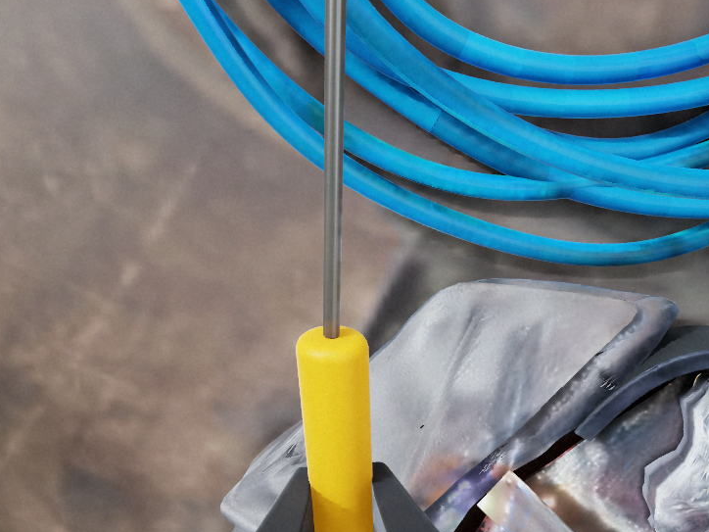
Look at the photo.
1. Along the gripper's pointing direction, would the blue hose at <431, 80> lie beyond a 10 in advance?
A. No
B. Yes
A. No
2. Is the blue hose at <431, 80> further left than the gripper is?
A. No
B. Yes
A. No
